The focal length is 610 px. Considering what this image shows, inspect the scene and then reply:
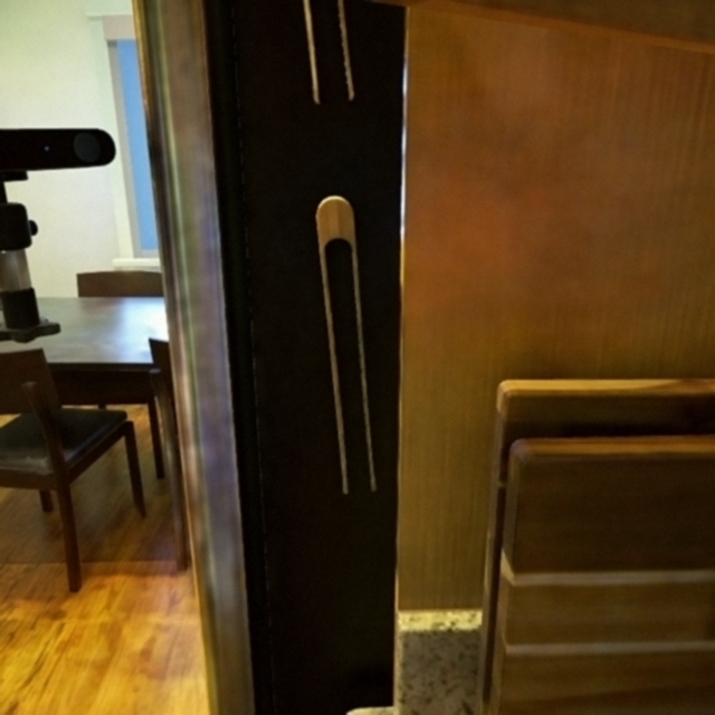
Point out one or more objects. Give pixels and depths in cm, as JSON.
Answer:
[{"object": "fridge door", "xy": [186, 76], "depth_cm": 39.7}, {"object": "chair", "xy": [50, 441], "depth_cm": 184.0}]

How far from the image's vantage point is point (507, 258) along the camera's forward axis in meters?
0.420

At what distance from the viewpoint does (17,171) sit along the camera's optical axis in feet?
1.384

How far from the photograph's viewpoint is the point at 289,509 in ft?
1.646

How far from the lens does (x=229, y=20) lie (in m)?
0.390

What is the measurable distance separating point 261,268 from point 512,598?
0.879ft

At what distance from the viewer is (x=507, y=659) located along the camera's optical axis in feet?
1.118

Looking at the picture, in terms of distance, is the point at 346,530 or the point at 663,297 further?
the point at 346,530

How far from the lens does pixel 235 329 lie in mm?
457

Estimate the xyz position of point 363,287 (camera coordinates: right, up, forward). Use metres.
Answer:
(0.004, 0.051, 0.443)

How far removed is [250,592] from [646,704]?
31.7cm

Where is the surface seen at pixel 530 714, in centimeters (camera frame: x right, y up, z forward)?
(10.0, -20.6, 35.4)

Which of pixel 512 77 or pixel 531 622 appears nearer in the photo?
pixel 531 622

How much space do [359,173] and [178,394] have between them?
217 mm

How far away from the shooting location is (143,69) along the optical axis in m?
0.402

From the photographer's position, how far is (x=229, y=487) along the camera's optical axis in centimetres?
49.6

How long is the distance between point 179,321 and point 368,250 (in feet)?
0.486

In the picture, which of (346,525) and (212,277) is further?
(346,525)
